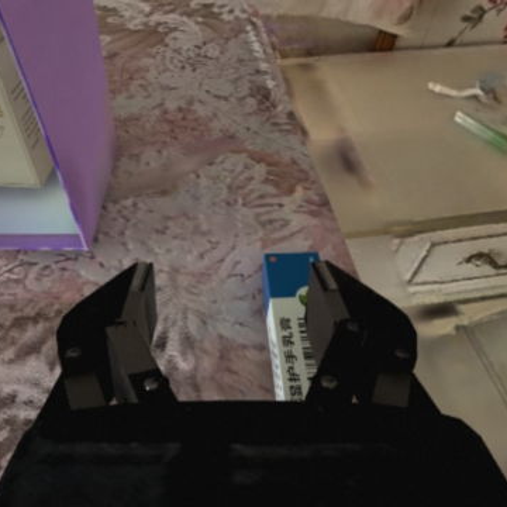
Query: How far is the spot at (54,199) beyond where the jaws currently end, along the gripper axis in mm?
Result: 152 millimetres
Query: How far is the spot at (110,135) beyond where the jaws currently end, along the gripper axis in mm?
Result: 194 millimetres
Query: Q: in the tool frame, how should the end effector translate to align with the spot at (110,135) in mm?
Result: 87 millimetres left / 19 millimetres up
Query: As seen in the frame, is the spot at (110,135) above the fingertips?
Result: yes
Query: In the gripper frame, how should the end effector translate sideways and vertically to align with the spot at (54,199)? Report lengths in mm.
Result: 122 millimetres left / 17 millimetres down
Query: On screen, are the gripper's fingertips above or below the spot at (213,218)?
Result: below
